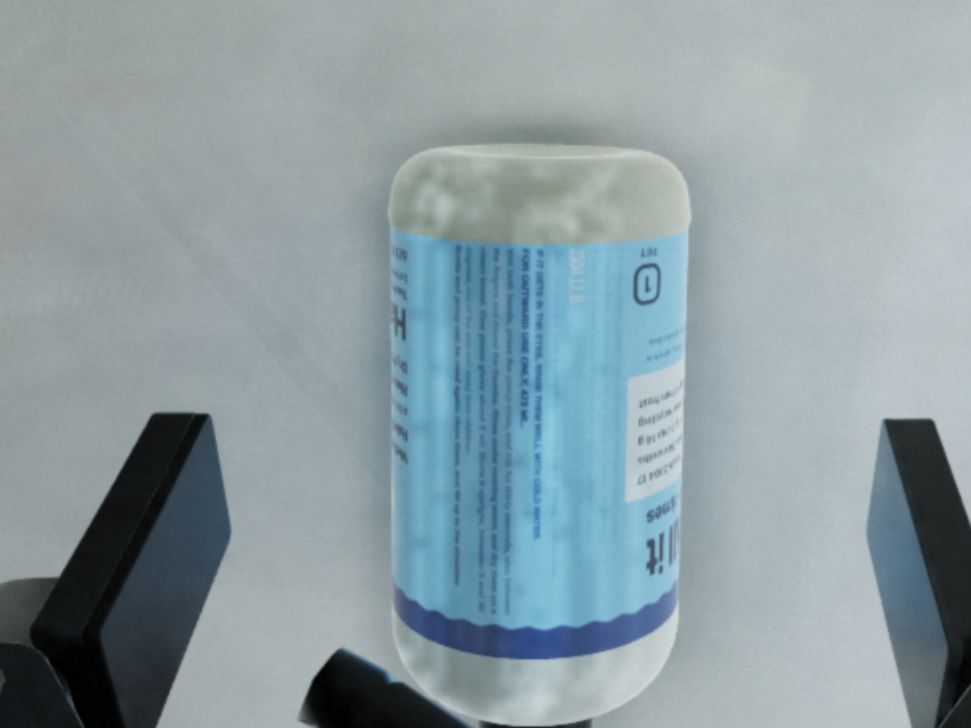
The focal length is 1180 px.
[request] open gripper how much for the bottle @ (x=494, y=557)? Reply in plain English.
[reply] About 6.3 centimeters across.
[request] Report the longest visible dimension of the bottle @ (x=494, y=557). Reply in plain English.
[reply] 12.1 centimeters, roughly.
[request] From this vantage point, how far off is the bottle @ (x=494, y=557)? Reply in plain English.
[reply] Roughly 24.1 centimeters.
